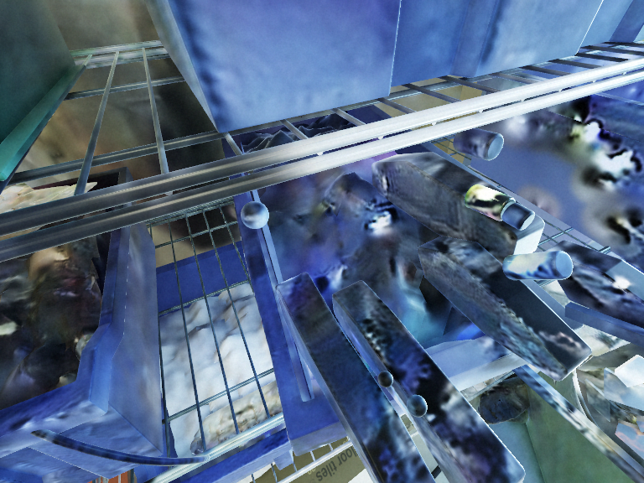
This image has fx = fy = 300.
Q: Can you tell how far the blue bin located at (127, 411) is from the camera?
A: 0.192 m or so.
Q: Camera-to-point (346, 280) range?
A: Depth: 0.218 m.
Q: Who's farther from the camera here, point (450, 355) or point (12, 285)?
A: Point (12, 285) is more distant.
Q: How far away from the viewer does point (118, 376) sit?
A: That's 0.194 m.
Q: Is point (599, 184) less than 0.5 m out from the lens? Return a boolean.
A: True
